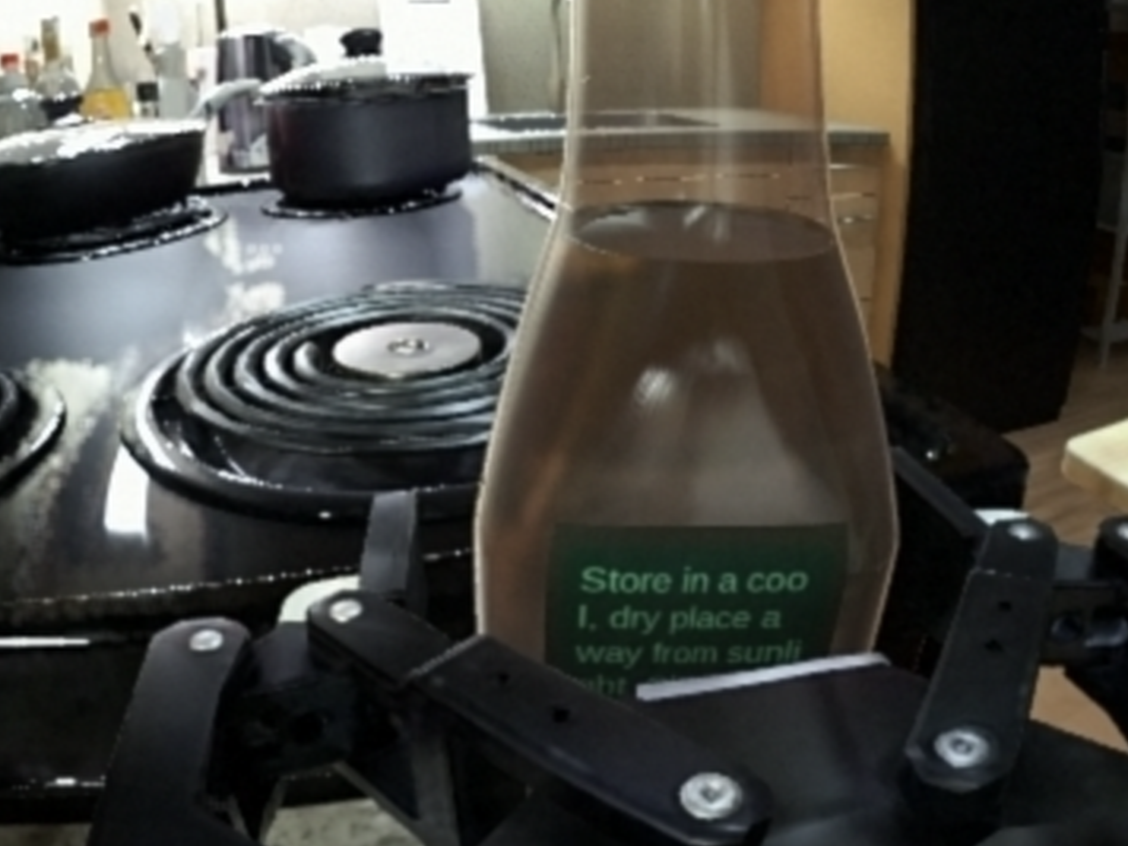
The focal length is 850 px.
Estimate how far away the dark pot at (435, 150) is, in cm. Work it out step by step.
True span ≈ 17.6 cm
Edge pixels: (266, 152), (472, 136)
Span in pixels = √((472 - 266)² + (152 - 136)²) = 207 px
Distance = focal length · true span / span in pixels = 850 · 17.6 / 207 = 72.3 cm
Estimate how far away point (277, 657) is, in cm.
10.9
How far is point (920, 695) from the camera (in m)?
0.083
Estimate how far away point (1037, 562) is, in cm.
9.8
